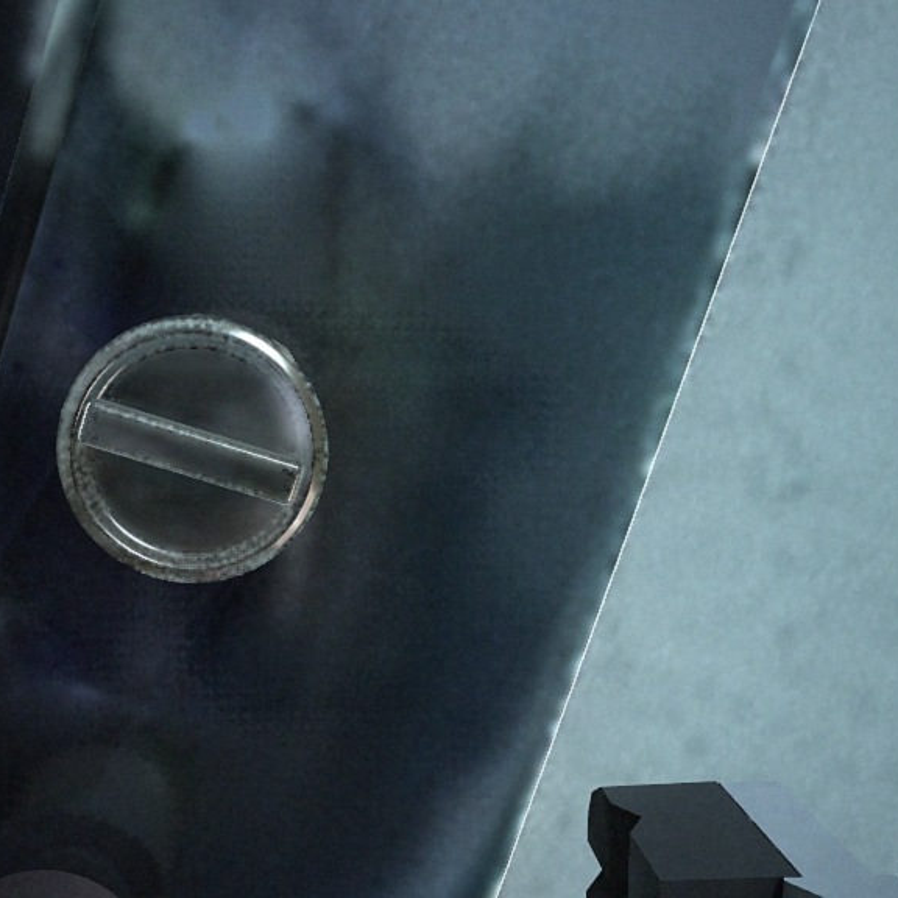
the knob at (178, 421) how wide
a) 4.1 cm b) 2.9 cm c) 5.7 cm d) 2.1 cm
a)
